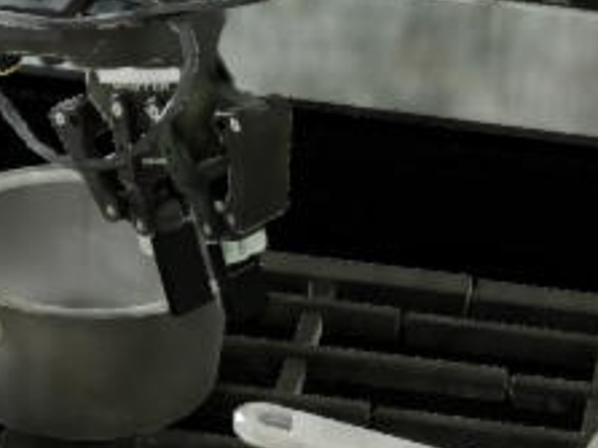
Could you estimate how far pixel <223, 38> is from the camera? Reply in plain English. Answer: 8.3 feet.
Based on this photo, what's the distance between pixel <223, 38> and pixel <596, 224>? Reply in plain English. Answer: About 0.7 feet.
Estimate the camera's range to pixel <569, 138>. Reply in plain English. Answer: 8.3 feet.
So how far away from us is pixel <30, 156> in this picture? Reply in plain English. Answer: Roughly 8.5 feet.
